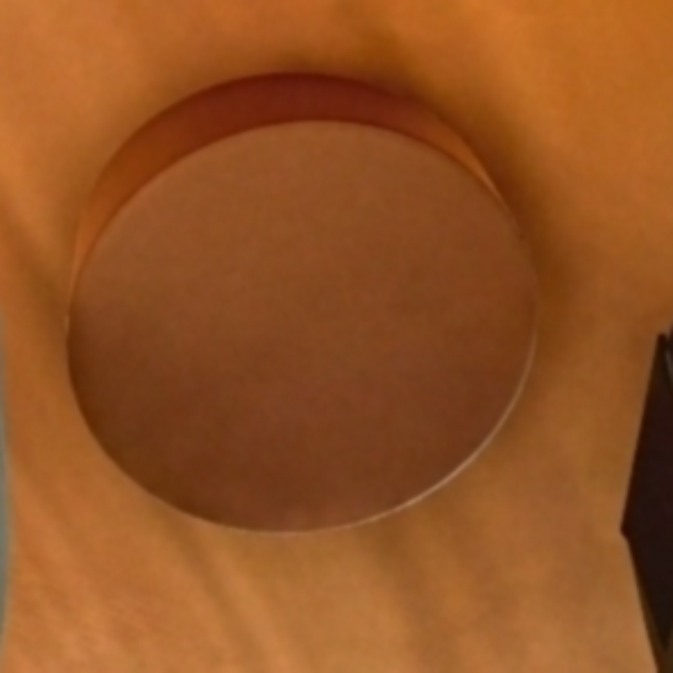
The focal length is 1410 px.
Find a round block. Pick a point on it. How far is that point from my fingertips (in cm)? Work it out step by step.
Where the fingertips would meet: at (320, 387), depth ≈ 11.8 cm
Round block: at (239, 335), depth ≈ 11.9 cm
Ahead = object depth - fingertip depth = 11.9 - 11.8 = 0.1 cm
Right of the fingertips ≈ -0.7 cm
Down from the fingertips ≈ -0.4 cm
Distance = √(ahead² + right² + down²) = √(0.1² + (-0.7)² + (-0.4)²) = 0.8 cm
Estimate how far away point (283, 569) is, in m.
0.158
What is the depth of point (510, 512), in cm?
15.4
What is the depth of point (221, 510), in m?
0.127
